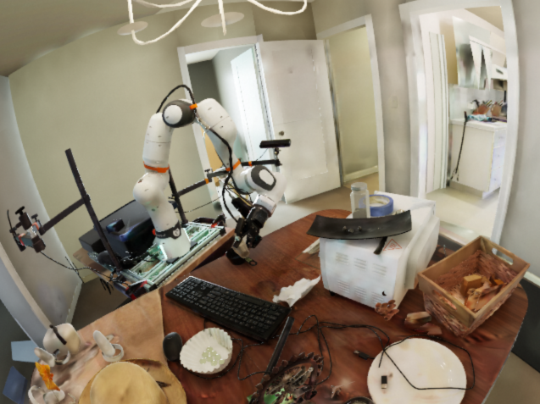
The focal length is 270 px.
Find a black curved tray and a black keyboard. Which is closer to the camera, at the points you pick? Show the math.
Black curved tray: at (405, 222), depth ≈ 62.5 cm
Black keyboard: at (258, 320), depth ≈ 71.6 cm
Compare the depths: 62.5 < 71.6
Closer to the camera: black curved tray
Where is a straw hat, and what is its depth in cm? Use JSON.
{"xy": [136, 395], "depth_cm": 41.3}
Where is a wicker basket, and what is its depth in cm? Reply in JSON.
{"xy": [438, 280], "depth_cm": 67.2}
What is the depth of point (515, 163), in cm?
144.1
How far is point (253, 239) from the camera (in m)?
0.992
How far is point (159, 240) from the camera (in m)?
1.070
